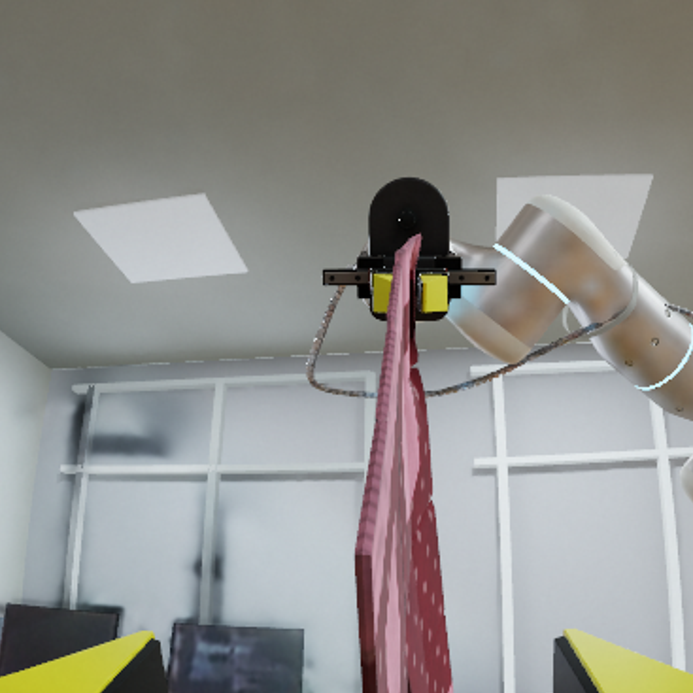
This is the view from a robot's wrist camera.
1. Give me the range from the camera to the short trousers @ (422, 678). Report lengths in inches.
15.7
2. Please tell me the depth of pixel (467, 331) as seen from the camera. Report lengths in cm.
71.0
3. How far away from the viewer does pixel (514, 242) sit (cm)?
69.6
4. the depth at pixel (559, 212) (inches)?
26.6
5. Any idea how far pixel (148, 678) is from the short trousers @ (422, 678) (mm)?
349
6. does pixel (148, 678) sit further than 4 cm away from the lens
Yes
